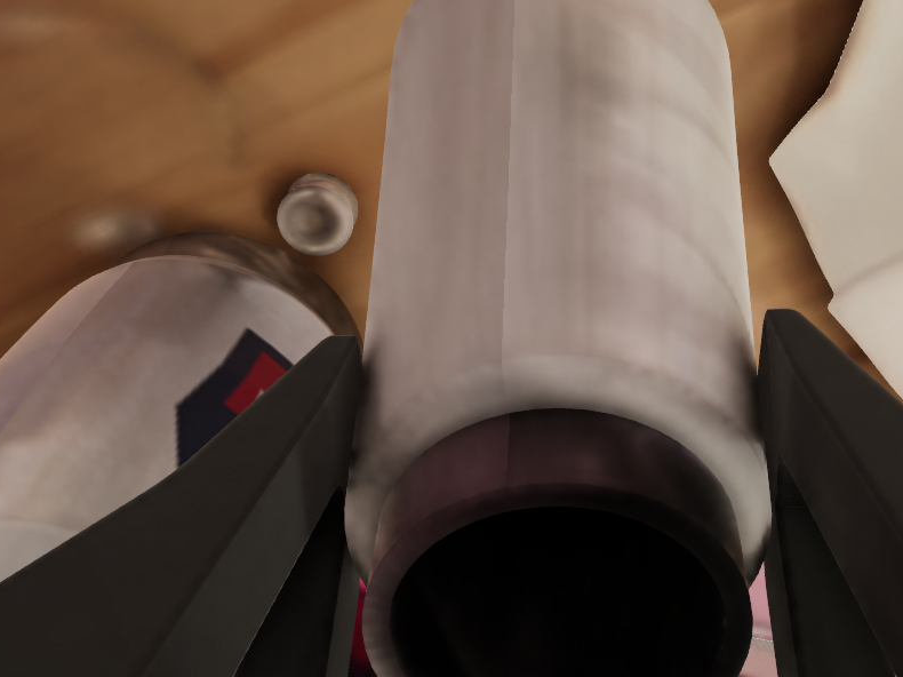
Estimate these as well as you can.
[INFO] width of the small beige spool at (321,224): 18 millimeters
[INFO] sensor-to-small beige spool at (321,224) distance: 322 millimeters
